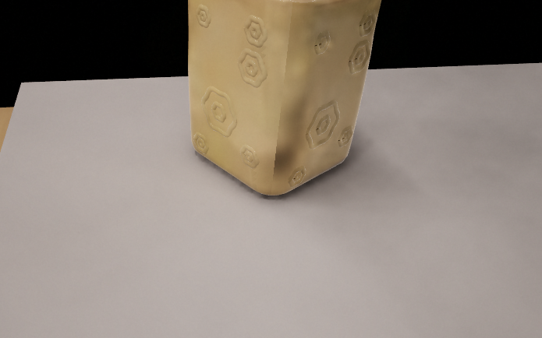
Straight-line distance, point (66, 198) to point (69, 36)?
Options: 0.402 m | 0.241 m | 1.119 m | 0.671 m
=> 1.119 m
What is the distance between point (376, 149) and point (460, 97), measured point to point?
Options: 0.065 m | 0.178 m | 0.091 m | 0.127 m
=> 0.127 m
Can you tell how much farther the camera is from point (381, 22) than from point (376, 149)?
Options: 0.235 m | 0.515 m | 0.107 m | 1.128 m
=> 1.128 m
